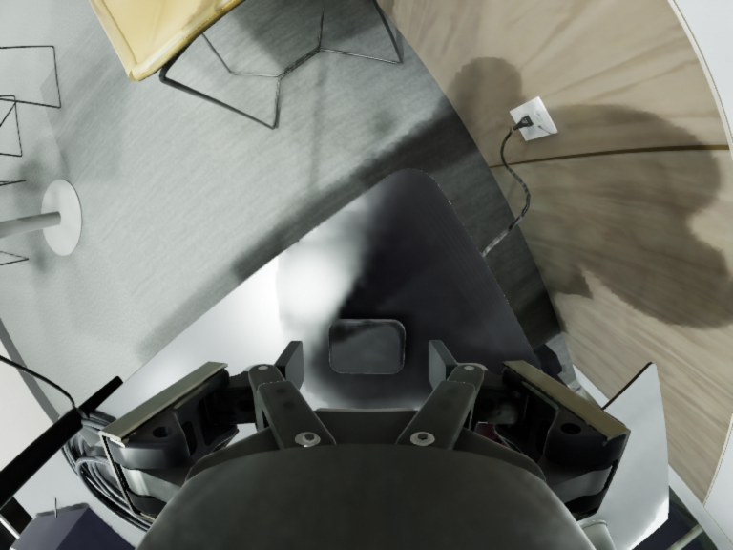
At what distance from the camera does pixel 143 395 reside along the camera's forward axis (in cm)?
19.9

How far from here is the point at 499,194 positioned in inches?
41.96

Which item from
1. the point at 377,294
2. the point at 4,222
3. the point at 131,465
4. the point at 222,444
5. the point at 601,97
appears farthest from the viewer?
the point at 4,222

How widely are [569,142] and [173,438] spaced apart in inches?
27.97

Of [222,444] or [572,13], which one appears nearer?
[222,444]

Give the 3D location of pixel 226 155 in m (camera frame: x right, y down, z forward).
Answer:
(-0.498, -0.427, 1.044)

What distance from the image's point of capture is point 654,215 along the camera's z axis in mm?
388

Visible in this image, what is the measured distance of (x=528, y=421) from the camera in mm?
109

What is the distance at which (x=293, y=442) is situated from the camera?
2.55 inches

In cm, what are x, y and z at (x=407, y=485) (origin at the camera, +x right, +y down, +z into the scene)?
(0.4, 2.1, 2.8)

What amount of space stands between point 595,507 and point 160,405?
0.427 ft

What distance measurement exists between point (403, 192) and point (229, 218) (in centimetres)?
108.2

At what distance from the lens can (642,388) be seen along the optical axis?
13.2cm

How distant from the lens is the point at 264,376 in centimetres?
10.9

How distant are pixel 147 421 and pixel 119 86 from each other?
1572 millimetres

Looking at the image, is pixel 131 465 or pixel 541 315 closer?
pixel 131 465

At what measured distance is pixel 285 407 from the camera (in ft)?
0.266
